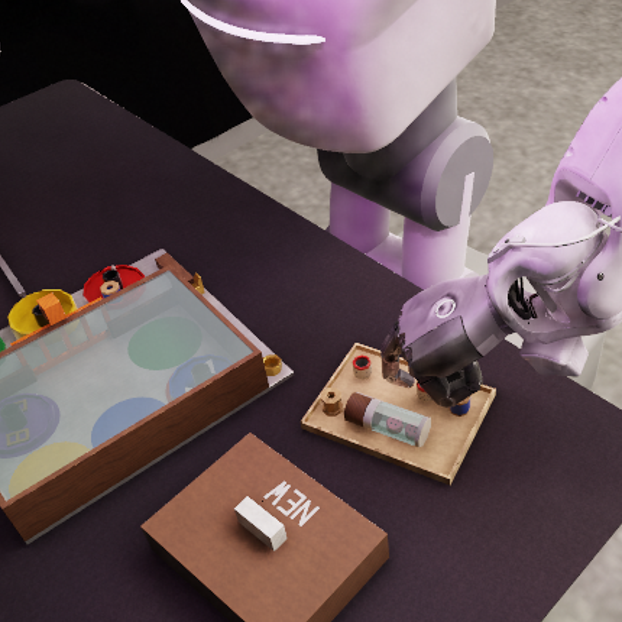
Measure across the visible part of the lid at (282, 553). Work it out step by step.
Actual span ≈ 18.2 cm
Edges: (198, 476), (341, 608)
Span in the image = sqrt((341 - 198)^2 + (608 - 476)^2) = 195 px
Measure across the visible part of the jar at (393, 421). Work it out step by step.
Actual span ≈ 6.6 cm
Edges: (366, 412), (427, 433)
Span in the image = sqrt((427 - 366)^2 + (433 - 412)^2) = 65 px
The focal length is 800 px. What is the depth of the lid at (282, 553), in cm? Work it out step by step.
Depth = focal length * actual span / span in the image = 800 * 18.2 / 195 = 74.7 cm
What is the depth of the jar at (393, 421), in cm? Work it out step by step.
Depth = focal length * actual span / span in the image = 800 * 6.6 / 65 = 81.2 cm
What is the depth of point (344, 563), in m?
0.680
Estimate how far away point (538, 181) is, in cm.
235.0
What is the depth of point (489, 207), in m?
2.271
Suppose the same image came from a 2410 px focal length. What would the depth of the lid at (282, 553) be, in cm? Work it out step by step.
Depth = focal length * actual span / span in the image = 2410 * 18.2 / 195 = 224.9 cm
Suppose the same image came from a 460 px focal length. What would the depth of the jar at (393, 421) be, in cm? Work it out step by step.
Depth = focal length * actual span / span in the image = 460 * 6.6 / 65 = 46.7 cm
